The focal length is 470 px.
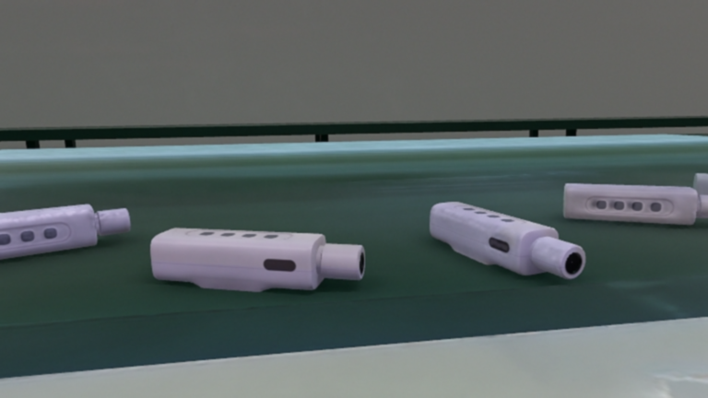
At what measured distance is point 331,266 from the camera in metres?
0.116

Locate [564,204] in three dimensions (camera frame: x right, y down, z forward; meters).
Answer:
(0.087, 0.002, 0.193)

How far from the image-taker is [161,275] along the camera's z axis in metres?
0.125

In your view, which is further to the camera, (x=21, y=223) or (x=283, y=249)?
(x=21, y=223)

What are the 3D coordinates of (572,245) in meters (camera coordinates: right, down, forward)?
(0.054, 0.012, 0.116)

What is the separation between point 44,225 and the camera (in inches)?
6.00

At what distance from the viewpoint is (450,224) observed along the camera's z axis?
153mm

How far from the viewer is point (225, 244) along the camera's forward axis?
0.393 ft

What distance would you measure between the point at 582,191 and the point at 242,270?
0.141 m

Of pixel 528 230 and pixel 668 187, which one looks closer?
pixel 528 230

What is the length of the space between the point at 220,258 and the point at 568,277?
0.289 feet

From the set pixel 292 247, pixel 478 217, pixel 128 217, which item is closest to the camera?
pixel 292 247

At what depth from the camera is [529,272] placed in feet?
0.414

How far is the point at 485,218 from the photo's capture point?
0.459ft

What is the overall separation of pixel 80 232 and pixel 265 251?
0.269ft

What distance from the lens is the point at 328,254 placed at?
0.383 ft

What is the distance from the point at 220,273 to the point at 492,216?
8.1 cm
